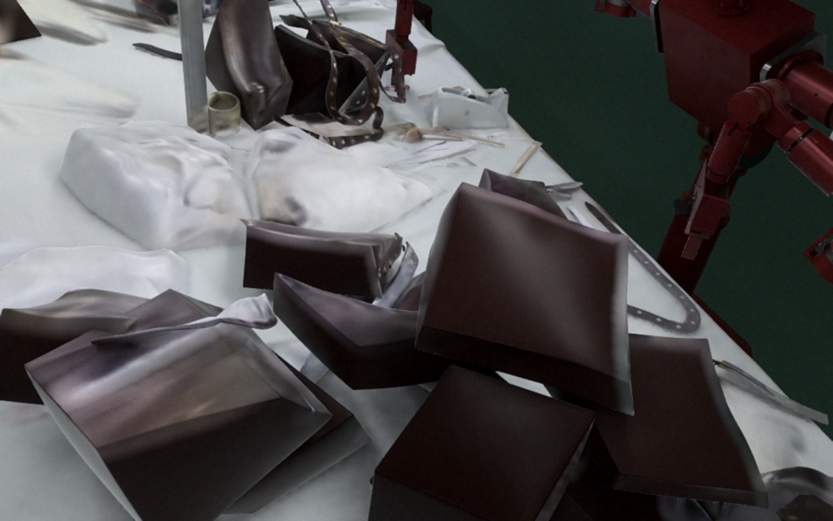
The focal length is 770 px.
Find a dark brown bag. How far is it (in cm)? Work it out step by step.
Pixel: (309, 249)
Endpoints: (244, 256), (414, 272)
Span in the image = √((414 − 244)² + (272 − 256)²) = 171 px
Actual span ≈ 32.9 cm
Depth = focal length × actual span ÷ span in the image = 770 × 32.9 ÷ 171 = 148.1 cm
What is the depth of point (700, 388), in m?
1.103
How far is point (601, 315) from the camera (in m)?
1.067
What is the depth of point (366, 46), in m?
2.051
